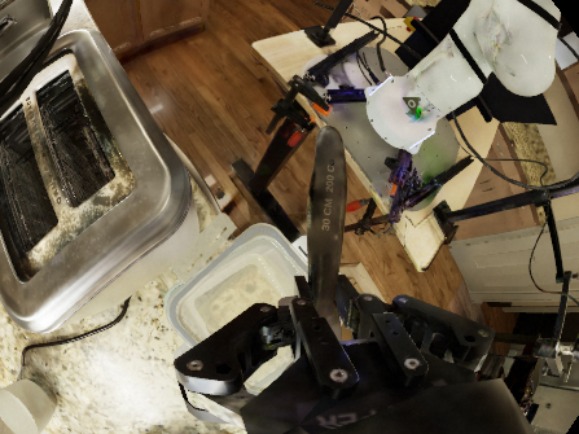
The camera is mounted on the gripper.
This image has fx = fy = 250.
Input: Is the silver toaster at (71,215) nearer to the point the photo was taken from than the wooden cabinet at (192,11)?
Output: Yes.
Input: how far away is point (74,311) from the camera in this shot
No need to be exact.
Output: 11 cm.
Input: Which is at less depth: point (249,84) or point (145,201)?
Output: Point (145,201).
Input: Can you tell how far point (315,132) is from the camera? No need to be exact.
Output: 155 cm.
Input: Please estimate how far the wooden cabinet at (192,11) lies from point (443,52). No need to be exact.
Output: 167 cm.
